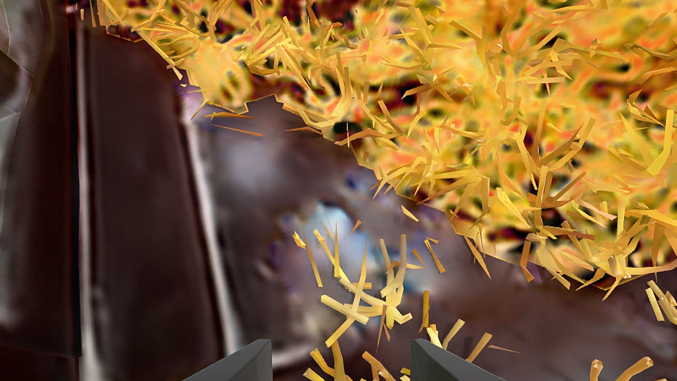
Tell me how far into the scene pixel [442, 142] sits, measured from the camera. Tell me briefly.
14.2 cm or so.
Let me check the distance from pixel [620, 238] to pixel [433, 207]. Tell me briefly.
About 5.4 cm, straight-line.
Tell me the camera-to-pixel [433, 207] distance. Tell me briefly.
Roughly 14.6 cm.
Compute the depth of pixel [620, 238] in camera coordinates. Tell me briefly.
About 12.4 cm from the camera.
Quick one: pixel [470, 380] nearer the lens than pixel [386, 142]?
yes
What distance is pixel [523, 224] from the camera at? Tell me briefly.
Somewhere near 13.4 cm.
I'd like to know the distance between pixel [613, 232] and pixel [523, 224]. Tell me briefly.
Just about 2.6 cm.
